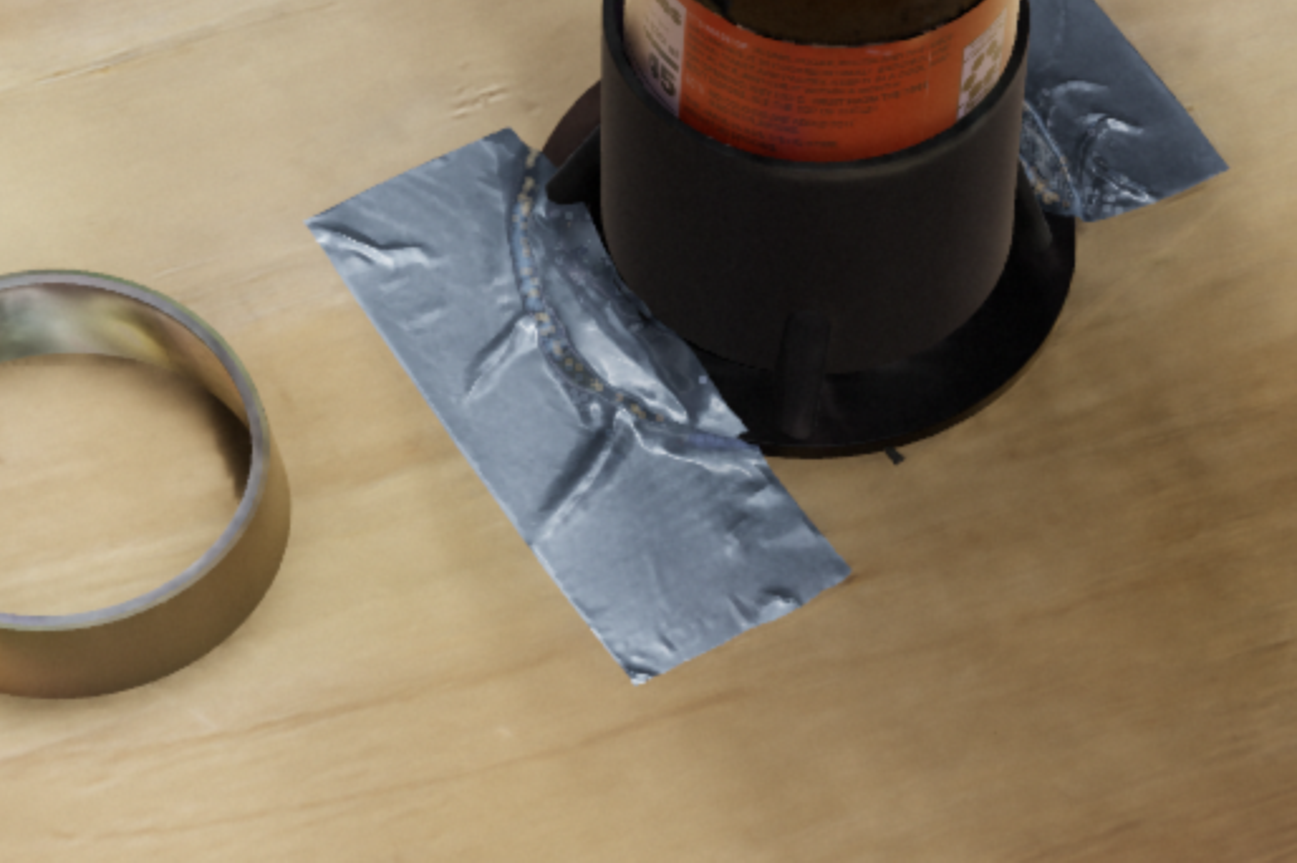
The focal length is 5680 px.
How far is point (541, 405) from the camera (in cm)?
107.7
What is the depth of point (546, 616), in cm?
104.8
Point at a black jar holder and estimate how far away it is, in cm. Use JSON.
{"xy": [914, 248], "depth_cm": 104.7}
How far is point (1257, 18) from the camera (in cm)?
113.6
